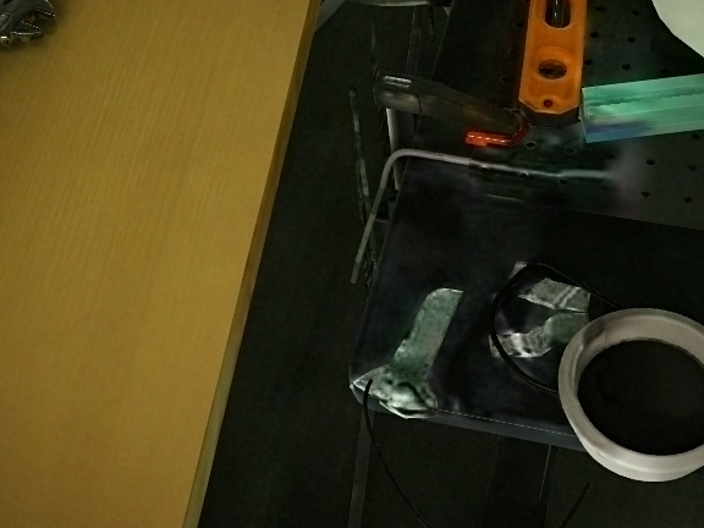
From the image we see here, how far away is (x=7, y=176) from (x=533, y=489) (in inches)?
37.04

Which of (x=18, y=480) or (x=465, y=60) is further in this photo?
(x=465, y=60)

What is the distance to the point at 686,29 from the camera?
0.707 m

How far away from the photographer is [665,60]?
748 millimetres

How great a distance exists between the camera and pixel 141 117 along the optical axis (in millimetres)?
735

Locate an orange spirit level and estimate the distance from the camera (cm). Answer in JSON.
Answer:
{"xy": [561, 53], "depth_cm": 73.4}

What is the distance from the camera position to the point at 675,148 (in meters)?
0.709

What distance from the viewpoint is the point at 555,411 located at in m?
0.634

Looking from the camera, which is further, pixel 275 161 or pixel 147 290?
pixel 275 161

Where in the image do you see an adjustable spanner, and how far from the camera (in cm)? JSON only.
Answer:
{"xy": [17, 23], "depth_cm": 77.6}

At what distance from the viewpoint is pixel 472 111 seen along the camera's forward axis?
708 mm

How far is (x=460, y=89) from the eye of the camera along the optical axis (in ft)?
2.516

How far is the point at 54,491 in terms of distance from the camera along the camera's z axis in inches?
23.82

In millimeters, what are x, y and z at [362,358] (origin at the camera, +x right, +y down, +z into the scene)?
(6, 56, 665)

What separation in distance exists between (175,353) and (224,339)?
2.9 cm

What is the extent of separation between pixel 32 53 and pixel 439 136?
0.283m

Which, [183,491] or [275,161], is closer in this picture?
[183,491]

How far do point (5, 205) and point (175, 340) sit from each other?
153 millimetres

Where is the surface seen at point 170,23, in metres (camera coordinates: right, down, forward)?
(-0.124, -0.165, 0.777)
